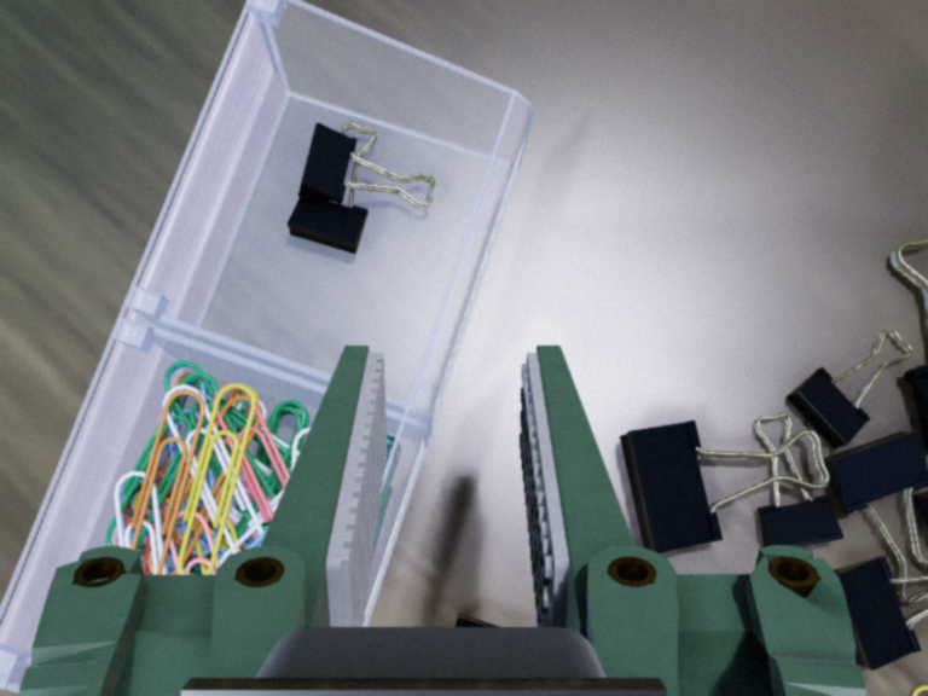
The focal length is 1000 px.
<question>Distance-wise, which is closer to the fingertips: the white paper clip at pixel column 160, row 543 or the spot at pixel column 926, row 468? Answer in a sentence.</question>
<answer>I'd say the white paper clip at pixel column 160, row 543.</answer>
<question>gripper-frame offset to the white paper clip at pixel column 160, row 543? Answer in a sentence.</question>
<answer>It's 0.070 m left, 0.048 m down and 0.021 m forward.</answer>
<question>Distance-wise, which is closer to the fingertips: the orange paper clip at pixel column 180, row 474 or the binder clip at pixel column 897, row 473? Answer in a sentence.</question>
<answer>I'd say the orange paper clip.</answer>
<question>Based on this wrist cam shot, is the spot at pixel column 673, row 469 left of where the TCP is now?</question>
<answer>No.</answer>
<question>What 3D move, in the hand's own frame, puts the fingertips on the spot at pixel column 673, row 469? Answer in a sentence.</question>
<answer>In the gripper's own frame, the offset from the fingertips to the spot at pixel column 673, row 469 is 0.057 m right, 0.046 m down and 0.051 m forward.</answer>
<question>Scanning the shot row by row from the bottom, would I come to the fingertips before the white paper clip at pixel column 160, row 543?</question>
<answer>No.</answer>
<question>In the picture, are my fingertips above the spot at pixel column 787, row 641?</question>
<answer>Yes.</answer>
